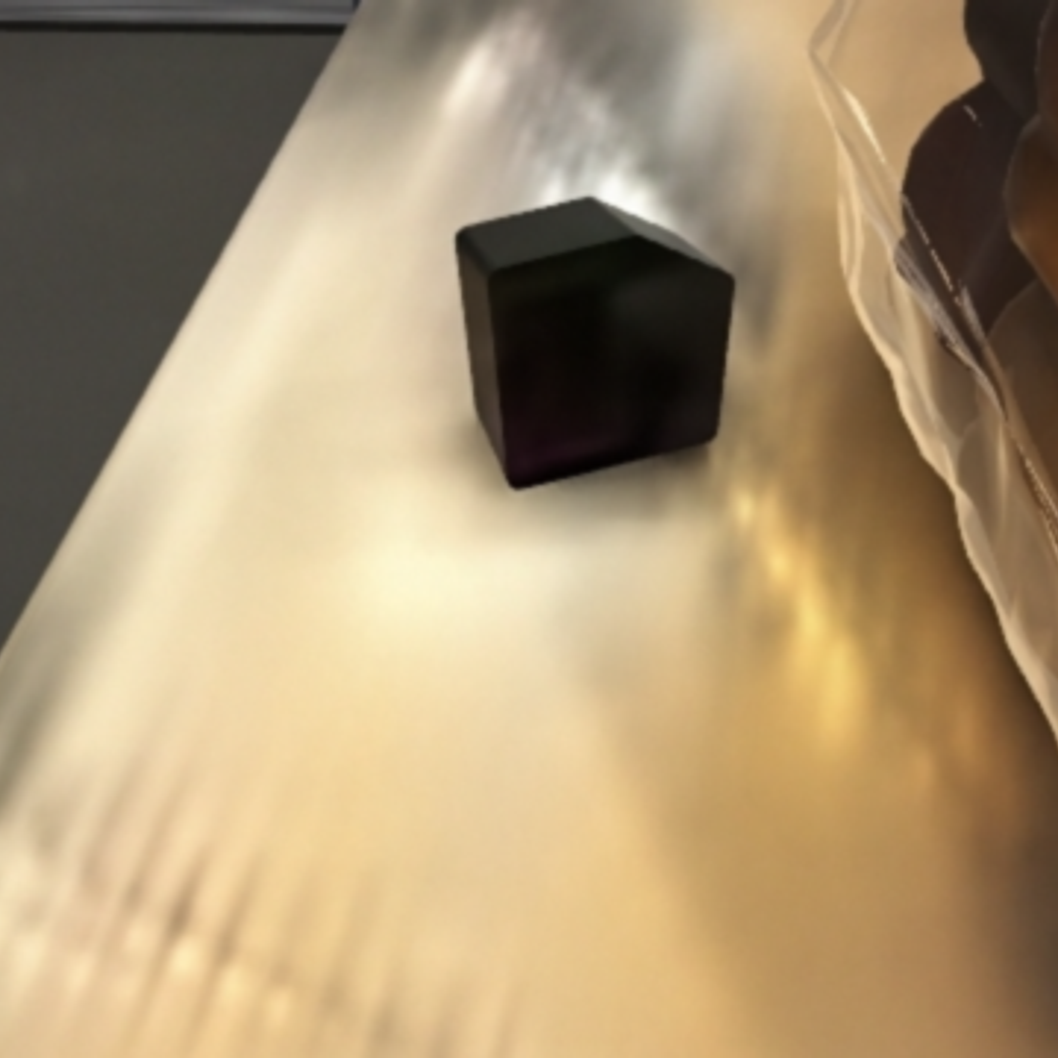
Q1. Quick check: width of the small black block?
A1. Around 39 millimeters

Q2. Please report the distance between the lens and the small black block.
A2. Around 254 millimeters

